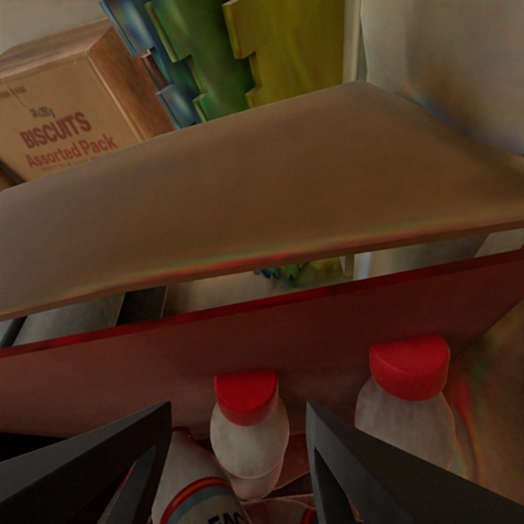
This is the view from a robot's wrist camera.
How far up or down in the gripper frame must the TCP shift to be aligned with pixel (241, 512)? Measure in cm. down: 6.1
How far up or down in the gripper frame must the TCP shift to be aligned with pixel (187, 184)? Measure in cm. up: 8.4
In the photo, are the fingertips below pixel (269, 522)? no
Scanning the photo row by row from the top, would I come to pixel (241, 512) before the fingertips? no
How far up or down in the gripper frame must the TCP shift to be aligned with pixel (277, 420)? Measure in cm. down: 1.8
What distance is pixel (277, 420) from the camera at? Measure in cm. 12.6
